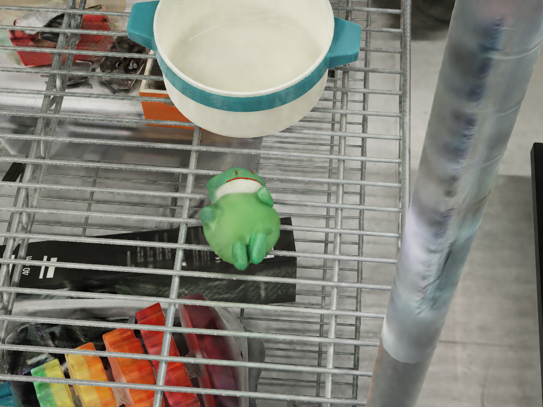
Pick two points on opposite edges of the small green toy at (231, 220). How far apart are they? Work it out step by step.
True span ≈ 4.9 cm
Endpoints: (203, 233), (273, 203)
Span in the image = sqrt((273 - 203)^2 + (233 - 203)^2) = 76 px
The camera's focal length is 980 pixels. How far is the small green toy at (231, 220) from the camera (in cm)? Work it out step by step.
Depth = focal length * true span / span in the image = 980 * 4.9 / 76 = 63.2 cm
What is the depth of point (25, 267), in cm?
116.5
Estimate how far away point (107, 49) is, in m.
1.225
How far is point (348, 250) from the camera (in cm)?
147.3
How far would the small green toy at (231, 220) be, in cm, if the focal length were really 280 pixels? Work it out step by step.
Depth = focal length * true span / span in the image = 280 * 4.9 / 76 = 18.1 cm
